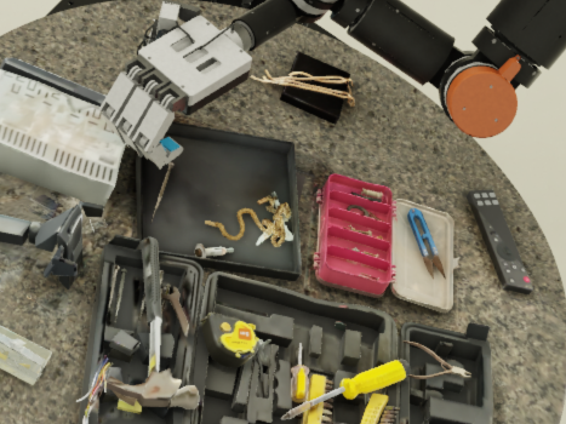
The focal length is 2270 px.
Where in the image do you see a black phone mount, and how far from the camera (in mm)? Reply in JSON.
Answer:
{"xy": [58, 230], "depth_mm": 2878}

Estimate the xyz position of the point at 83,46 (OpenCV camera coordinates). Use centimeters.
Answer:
(-28.1, -23.3, 319.2)

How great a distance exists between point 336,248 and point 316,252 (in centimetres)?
3.0

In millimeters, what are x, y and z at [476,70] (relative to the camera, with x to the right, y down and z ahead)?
(250, -182, 2918)

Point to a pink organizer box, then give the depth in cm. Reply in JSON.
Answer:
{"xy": [395, 265], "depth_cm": 311.6}

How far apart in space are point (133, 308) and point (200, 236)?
0.175 meters

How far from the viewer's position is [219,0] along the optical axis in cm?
376.0

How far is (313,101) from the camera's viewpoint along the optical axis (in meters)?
3.250

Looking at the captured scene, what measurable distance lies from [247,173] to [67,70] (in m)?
0.289

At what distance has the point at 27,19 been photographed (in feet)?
13.742

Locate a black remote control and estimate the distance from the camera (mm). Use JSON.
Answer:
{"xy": [508, 267], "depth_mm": 3188}

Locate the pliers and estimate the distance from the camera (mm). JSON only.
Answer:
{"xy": [461, 372], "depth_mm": 3031}

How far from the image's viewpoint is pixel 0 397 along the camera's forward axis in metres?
2.808

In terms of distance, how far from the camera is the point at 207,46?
2.932m

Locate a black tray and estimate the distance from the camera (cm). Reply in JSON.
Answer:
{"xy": [205, 173], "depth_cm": 312.5}

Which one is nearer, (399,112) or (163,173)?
(163,173)

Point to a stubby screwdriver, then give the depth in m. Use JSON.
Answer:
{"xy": [296, 393], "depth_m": 2.914}

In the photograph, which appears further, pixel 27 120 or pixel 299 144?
pixel 299 144

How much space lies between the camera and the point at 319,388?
9.601ft

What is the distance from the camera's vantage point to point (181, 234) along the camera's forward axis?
304.9 centimetres

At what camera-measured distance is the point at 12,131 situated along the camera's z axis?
2991mm

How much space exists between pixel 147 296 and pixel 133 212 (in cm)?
17.8
